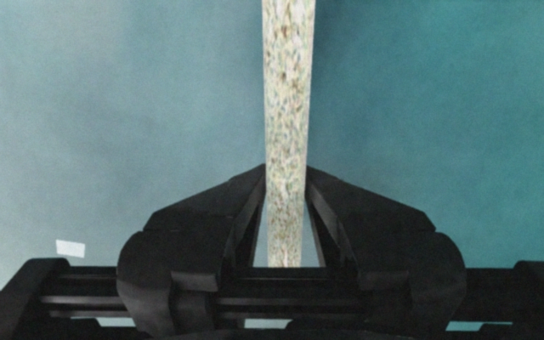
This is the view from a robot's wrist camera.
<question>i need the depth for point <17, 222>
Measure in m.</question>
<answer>approx. 0.250 m</answer>
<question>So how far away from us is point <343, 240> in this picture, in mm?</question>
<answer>approx. 93 mm</answer>
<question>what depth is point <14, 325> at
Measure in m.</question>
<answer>approx. 0.078 m</answer>
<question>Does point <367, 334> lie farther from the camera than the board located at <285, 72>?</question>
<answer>no</answer>
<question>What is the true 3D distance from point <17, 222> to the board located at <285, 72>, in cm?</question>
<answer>approx. 25.6 cm</answer>
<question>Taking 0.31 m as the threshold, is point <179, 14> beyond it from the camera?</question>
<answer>no</answer>
